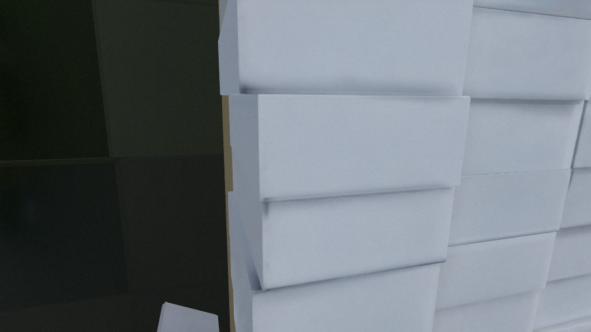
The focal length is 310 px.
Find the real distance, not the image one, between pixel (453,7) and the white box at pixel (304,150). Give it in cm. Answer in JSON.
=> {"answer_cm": 8.4}
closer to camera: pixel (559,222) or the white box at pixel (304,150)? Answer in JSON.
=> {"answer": "white box at pixel (304,150)"}
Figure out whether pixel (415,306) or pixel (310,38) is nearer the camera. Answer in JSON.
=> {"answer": "pixel (310,38)"}
